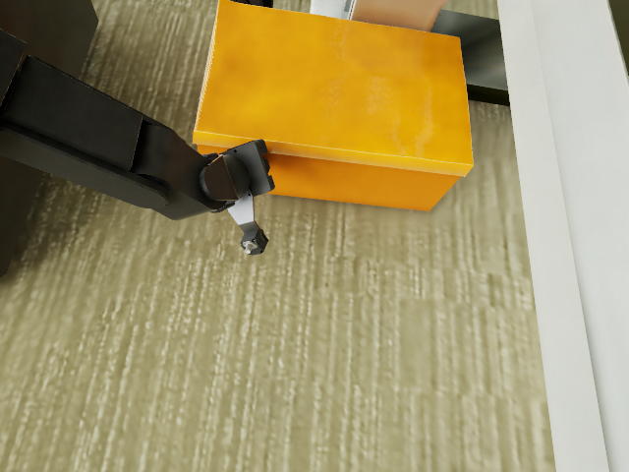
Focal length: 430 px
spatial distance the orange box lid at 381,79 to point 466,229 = 12 inches
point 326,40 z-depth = 26 inches
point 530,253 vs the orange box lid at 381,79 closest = point 530,253
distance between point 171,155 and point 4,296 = 16 inches
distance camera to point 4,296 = 24 inches
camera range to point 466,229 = 30 inches
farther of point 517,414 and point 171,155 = point 517,414
